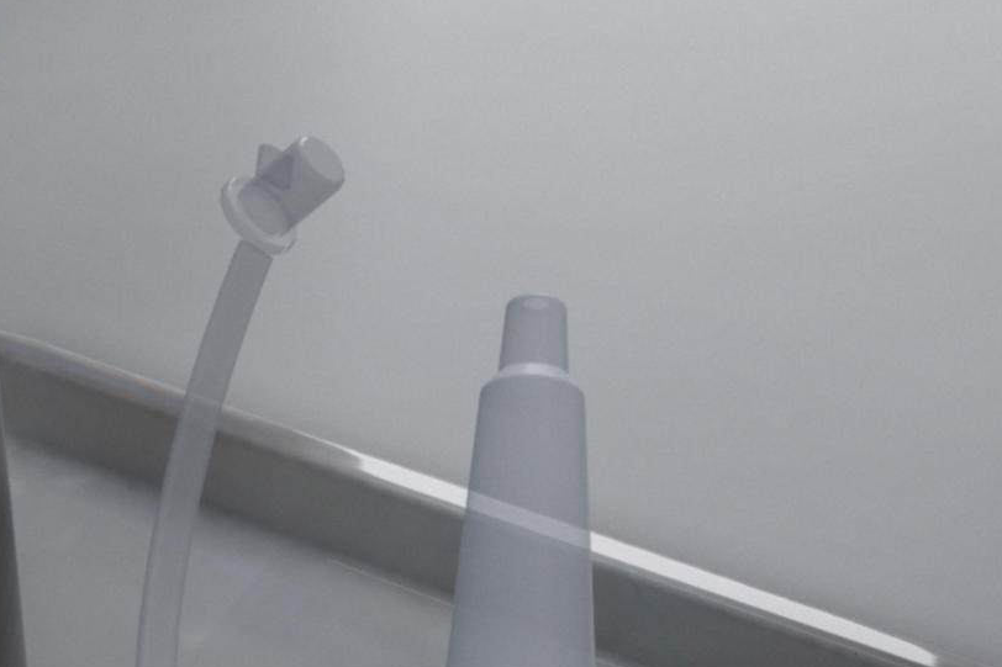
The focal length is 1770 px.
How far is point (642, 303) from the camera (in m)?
0.33
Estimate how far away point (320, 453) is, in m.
0.28
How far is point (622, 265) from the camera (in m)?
0.34
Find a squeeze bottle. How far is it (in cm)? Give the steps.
Pixel: (302, 180)
Edges: (137, 646), (297, 138)
Size in the image = √((297 - 137)² + (646 - 138)²) = 533 px
Actual size ≈ 5.0 cm
Distance from the camera = focal length · actual size / size in the image = 1770 · 5.0 / 533 = 16.6 cm
